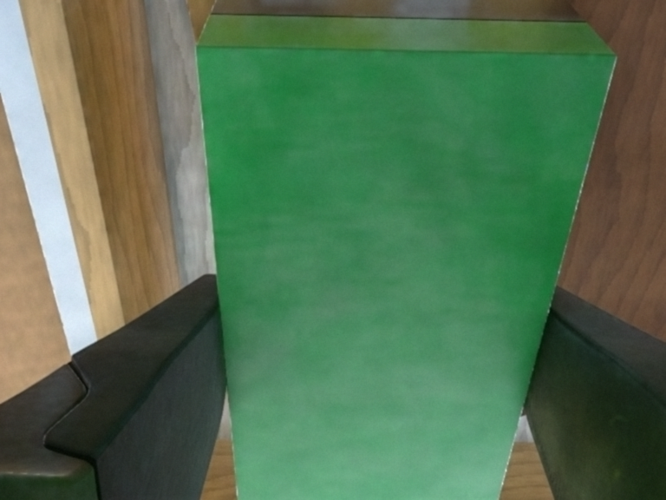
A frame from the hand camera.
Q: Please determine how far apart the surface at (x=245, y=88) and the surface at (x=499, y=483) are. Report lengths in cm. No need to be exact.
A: approx. 7 centimetres
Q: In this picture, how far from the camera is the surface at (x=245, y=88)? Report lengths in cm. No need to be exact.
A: approx. 7 centimetres
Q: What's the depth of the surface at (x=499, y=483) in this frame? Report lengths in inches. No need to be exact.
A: approx. 4 inches
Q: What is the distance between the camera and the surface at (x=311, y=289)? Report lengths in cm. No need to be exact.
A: approx. 9 centimetres
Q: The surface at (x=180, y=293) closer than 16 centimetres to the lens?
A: yes
